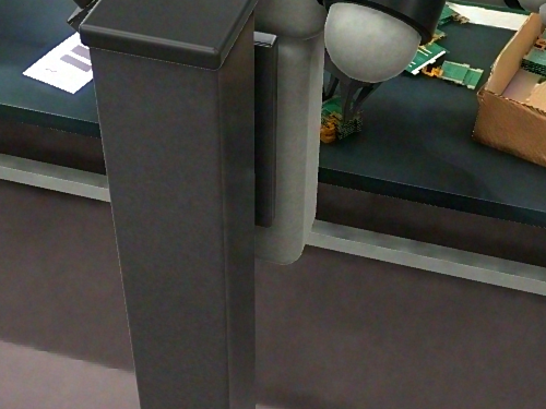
Nearer to camera: the spot at pixel 191,0, or the spot at pixel 81,61? spot at pixel 191,0
Which one is less deep in the scene, the green board at 334,109 or the spot at pixel 424,245? green board at 334,109
How far does the spot at pixel 306,2 lie from the point of view of this shot? Report lengths in metres. Number only. 0.84
Who's closer to the camera, the spot at pixel 235,332 or the spot at pixel 384,168? spot at pixel 235,332
Give me the range from the camera to the spot at pixel 50,100. Report lengths in metres. Number only. 1.45
Find the real distance, not the image one, between the green board at 334,109 and the spot at pixel 306,2. Report lengths in metres. Number only. 0.55
